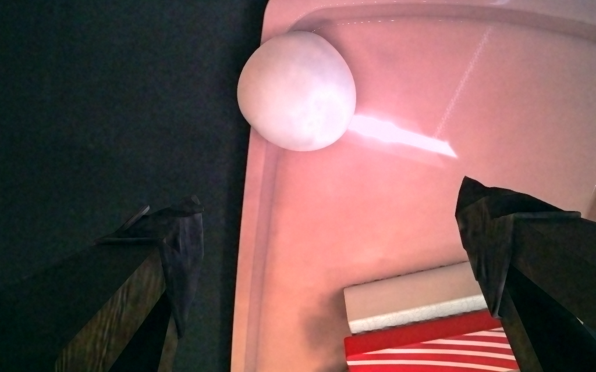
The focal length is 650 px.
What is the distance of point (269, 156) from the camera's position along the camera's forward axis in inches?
9.21

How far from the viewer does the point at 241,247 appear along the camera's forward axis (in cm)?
25.2

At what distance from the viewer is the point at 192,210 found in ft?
0.457

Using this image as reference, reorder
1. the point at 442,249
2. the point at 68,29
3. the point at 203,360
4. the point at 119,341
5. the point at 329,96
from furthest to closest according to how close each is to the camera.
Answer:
the point at 203,360, the point at 442,249, the point at 68,29, the point at 329,96, the point at 119,341

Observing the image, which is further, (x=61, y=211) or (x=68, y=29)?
(x=61, y=211)

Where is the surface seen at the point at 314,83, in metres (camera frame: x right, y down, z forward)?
(0.005, -0.031, 0.194)

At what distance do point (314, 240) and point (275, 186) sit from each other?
0.031m

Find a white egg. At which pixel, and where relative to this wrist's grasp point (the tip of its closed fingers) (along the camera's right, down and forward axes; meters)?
(278,99), offset (-0.012, -0.030, 0.049)

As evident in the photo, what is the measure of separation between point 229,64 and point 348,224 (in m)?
0.081

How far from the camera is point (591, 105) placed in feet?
0.774

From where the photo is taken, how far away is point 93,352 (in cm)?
8.4

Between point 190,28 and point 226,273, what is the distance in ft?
0.352

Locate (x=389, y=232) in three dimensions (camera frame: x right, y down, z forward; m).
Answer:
(0.037, 0.019, 0.264)

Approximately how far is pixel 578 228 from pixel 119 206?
18.9 centimetres

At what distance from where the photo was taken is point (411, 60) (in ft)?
0.736

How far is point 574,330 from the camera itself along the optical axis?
11.6 centimetres

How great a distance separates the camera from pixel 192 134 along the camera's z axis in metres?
0.240

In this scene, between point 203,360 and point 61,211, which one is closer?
point 61,211
